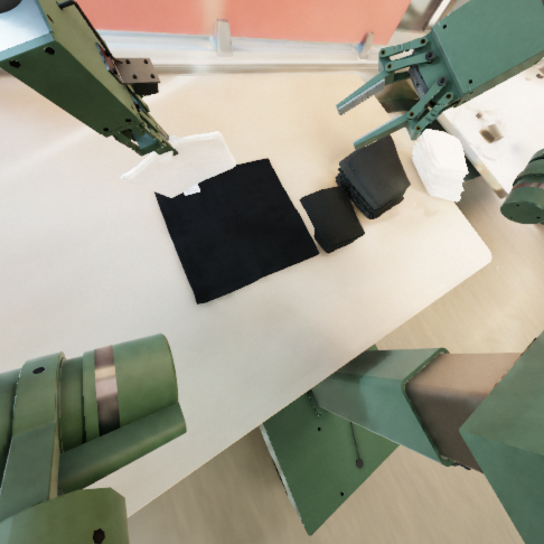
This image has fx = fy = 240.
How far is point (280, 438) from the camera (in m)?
0.799
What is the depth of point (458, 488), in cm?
119.1
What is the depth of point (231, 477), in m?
0.958
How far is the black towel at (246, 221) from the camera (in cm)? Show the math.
Physical span ≈ 31.0 cm
Edge pixels: (175, 249), (292, 203)
Span in pixels = √((292 − 175)² + (249 − 203)²) = 126 px
Depth = focal length × physical span / span in pixels = 240 × 31.0 / 126 = 59.0 cm
